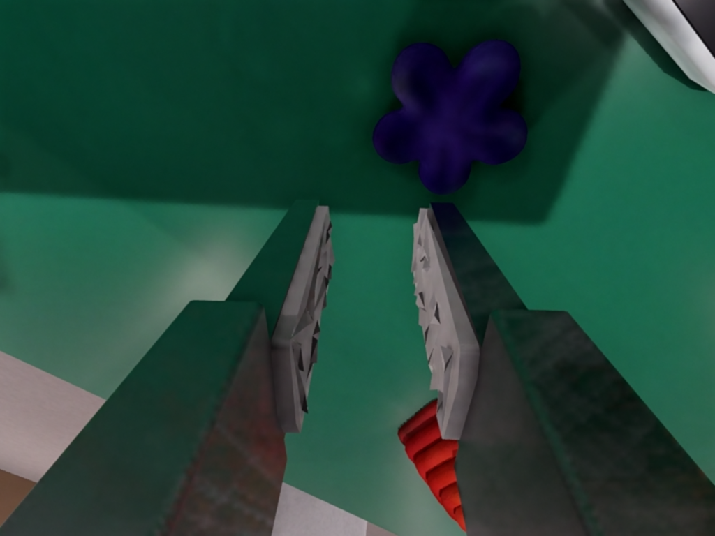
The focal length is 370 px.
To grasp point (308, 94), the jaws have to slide left.
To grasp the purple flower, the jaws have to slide right.
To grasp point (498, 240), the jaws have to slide right.
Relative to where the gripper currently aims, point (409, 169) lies one centimetre right and one centimetre up.
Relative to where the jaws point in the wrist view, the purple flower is two centimetres up.
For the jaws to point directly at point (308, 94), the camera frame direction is up.
